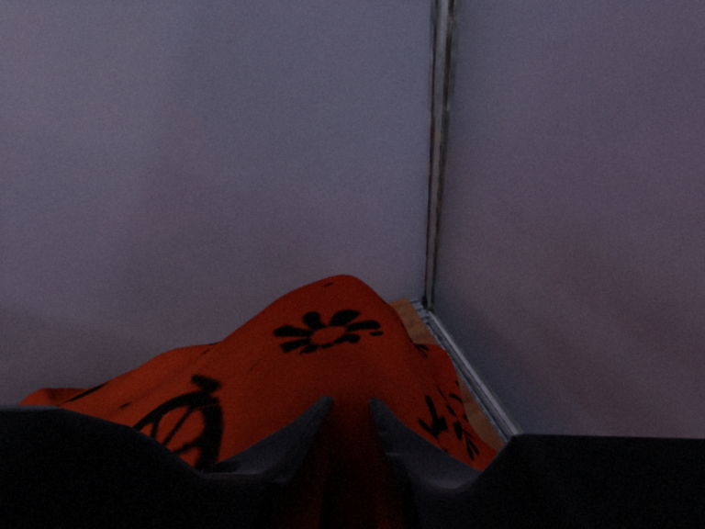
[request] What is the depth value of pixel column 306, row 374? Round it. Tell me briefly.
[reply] Looks like 14 cm.
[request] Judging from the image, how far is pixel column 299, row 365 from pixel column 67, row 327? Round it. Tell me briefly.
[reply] Close to 62 cm.
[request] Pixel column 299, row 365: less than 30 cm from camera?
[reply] yes
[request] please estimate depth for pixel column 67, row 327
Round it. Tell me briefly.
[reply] Pixel column 67, row 327 sits about 48 cm away.
